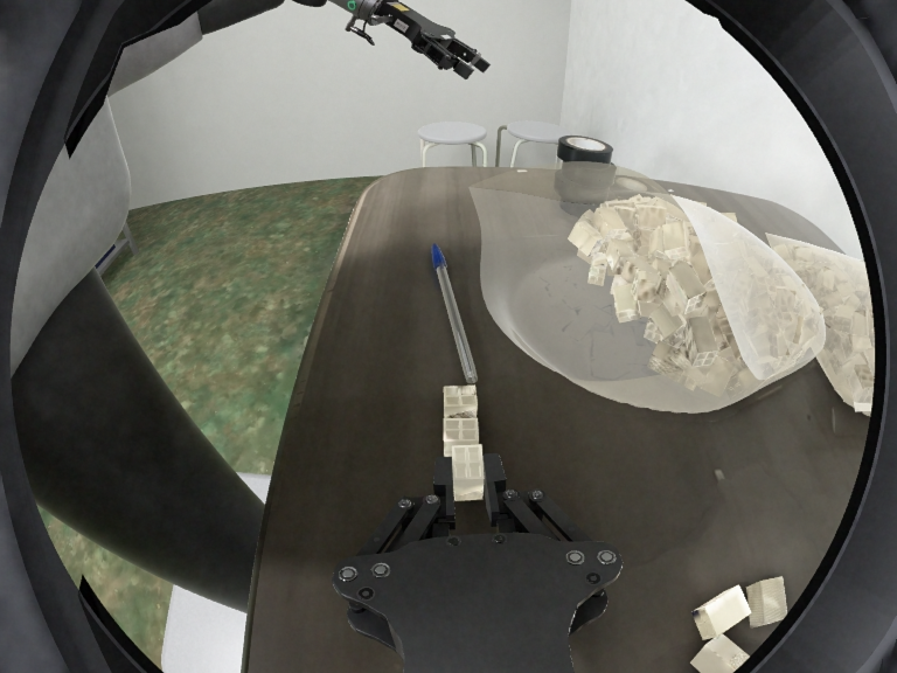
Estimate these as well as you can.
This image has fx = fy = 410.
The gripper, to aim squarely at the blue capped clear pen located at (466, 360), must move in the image up.
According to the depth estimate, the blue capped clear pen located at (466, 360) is 0.25 m from the camera.
